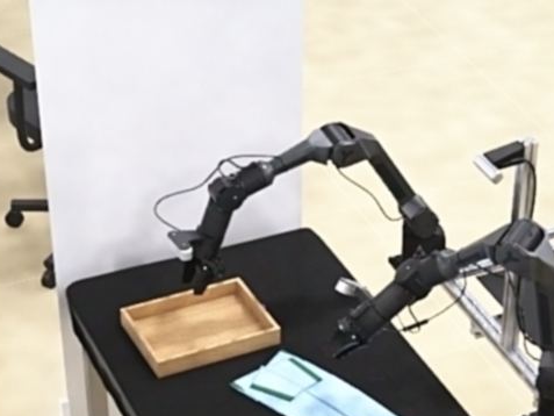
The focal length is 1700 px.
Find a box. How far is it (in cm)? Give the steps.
Pixel: (195, 341)
Opposite edges: (135, 344), (265, 308)
Span in pixels = √((265 - 135)² + (344 - 308)²) = 135 px
Real span ≈ 28.7 cm
Distance = focal length × real span / span in pixels = 1700 × 28.7 / 135 = 361.4 cm
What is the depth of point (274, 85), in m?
3.72
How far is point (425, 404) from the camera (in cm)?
341.3
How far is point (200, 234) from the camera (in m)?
3.49
